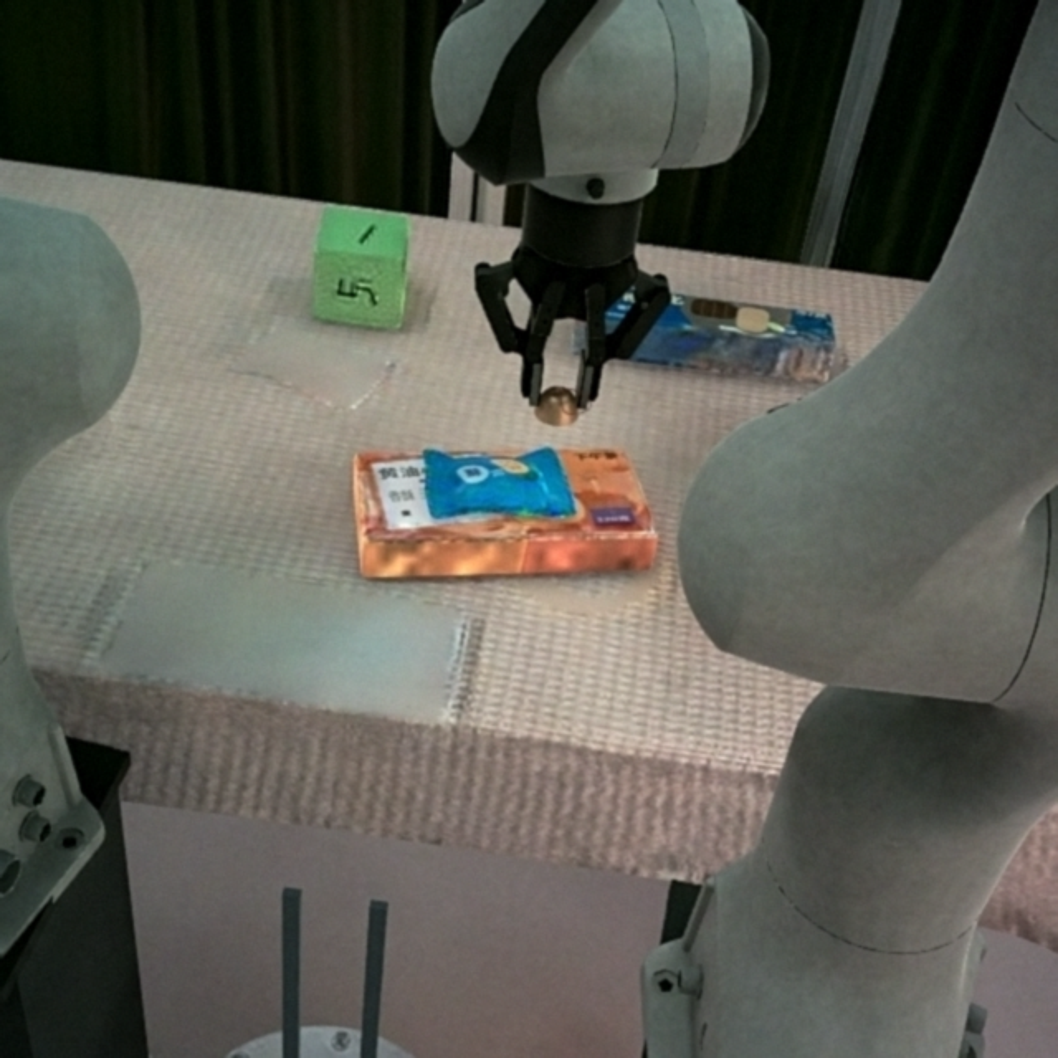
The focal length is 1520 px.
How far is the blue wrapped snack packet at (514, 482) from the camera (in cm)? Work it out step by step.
True size ~ 10.3 cm
Endpoints: (425, 485), (568, 481)
Size in pixels = sqrt((568 - 425)**2 + (485 - 481)**2) = 143 px
Distance = focal length * true size / size in pixels = 1520 * 10.3 / 143 = 109.5 cm
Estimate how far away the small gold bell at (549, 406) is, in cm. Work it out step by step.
True size ~ 2.9 cm
Endpoints: (535, 406), (576, 406)
Size in pixels = 576 - 535 = 41 px
Distance = focal length * true size / size in pixels = 1520 * 2.9 / 41 = 107.5 cm
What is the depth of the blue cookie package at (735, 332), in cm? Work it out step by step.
True size ~ 6.2 cm
Endpoints: (730, 373), (739, 302)
Size in pixels = sqrt((739 - 730)**2 + (373 - 302)**2) = 72 px
Distance = focal length * true size / size in pixels = 1520 * 6.2 / 72 = 130.9 cm
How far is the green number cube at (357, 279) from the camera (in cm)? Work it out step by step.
True size ~ 9.7 cm
Endpoints: (353, 323), (366, 210)
Size in pixels = sqrt((366 - 353)**2 + (323 - 210)**2) = 114 px
Distance = focal length * true size / size in pixels = 1520 * 9.7 / 114 = 129.3 cm
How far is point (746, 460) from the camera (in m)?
0.578
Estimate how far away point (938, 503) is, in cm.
53.3
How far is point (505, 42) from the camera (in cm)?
74.5
